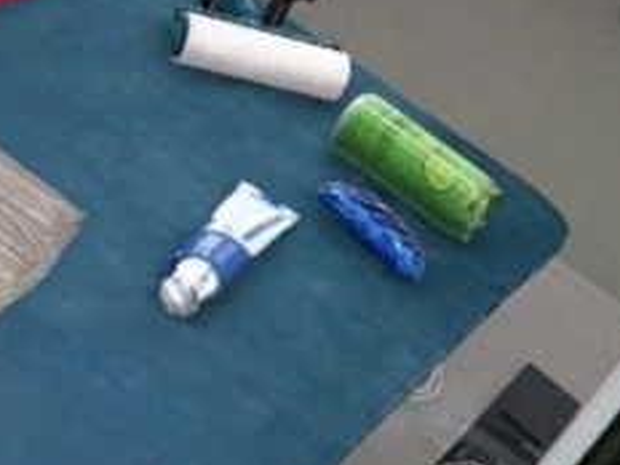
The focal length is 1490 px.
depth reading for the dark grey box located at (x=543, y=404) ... 2.5 m.
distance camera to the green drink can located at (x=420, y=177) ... 1.3 m.
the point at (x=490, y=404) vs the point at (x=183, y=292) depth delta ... 1.4 m.
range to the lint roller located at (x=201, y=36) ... 1.3 m.
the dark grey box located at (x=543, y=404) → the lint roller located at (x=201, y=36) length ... 1.4 m.
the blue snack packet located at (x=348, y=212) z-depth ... 1.2 m.
